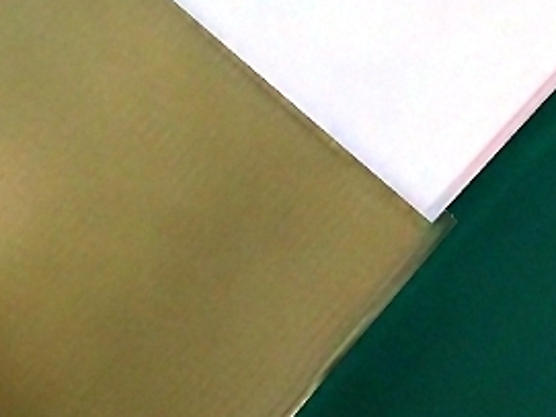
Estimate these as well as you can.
Measured from the camera, the point at x=93, y=138 is 26.7 centimeters away.
The point at x=460, y=175 lies at a distance from the point at x=3, y=29 of about 9.4 centimeters.
The point at x=280, y=364 has a depth from the camera of 28.6 centimeters.
The image puts the point at x=128, y=226 at a depth of 27.3 centimeters.
